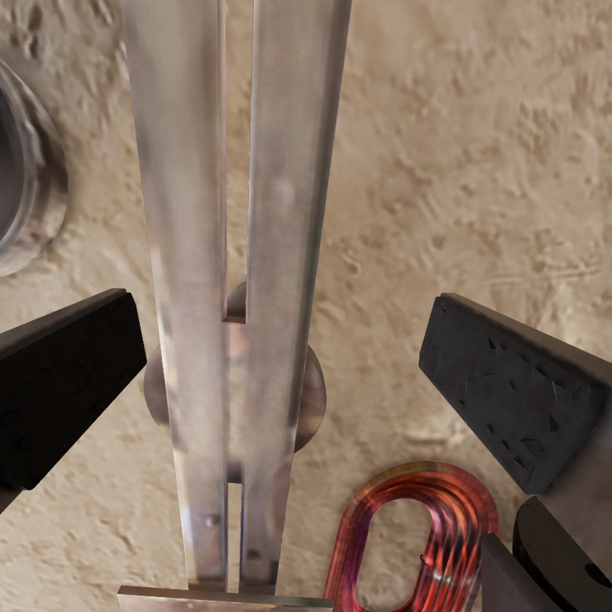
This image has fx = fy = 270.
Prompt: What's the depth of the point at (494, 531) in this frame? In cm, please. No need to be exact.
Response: 33cm

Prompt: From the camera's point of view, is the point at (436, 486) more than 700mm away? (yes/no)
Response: No

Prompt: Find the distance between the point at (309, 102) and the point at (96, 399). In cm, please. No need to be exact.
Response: 11cm

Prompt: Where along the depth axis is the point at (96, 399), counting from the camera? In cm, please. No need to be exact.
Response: 6cm

